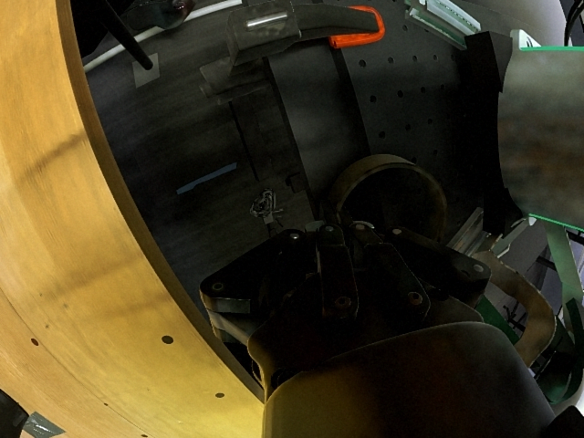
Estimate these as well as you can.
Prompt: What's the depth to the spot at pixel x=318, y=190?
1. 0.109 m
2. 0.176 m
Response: 2

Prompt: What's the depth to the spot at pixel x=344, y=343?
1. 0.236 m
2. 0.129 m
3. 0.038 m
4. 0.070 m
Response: 4

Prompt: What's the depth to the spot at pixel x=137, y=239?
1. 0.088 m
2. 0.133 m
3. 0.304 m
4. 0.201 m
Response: 2

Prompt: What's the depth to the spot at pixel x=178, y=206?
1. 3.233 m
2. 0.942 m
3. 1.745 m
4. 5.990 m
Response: 2

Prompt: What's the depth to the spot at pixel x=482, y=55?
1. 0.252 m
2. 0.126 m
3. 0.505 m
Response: 2

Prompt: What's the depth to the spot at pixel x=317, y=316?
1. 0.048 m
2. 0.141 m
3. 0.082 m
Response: 3

